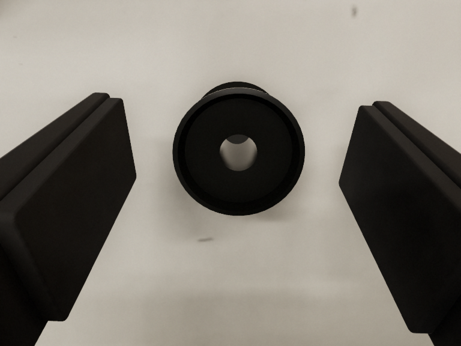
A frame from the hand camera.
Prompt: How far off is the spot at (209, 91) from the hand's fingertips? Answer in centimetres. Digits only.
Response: 3.1

